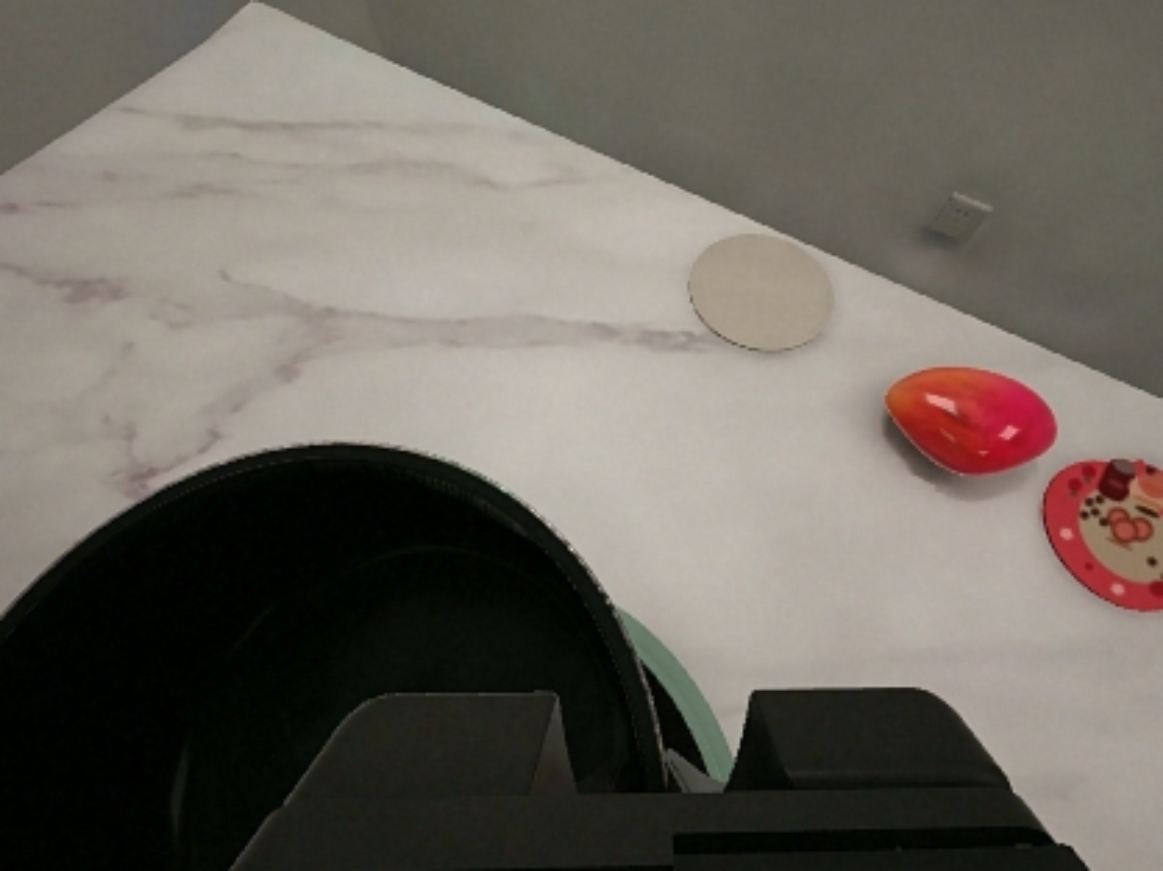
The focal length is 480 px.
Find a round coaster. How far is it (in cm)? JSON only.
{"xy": [722, 285], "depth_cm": 40.3}
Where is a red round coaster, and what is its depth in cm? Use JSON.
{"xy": [1131, 538], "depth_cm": 34.2}
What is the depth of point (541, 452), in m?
0.34
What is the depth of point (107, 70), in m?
0.90
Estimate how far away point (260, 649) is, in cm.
19.7
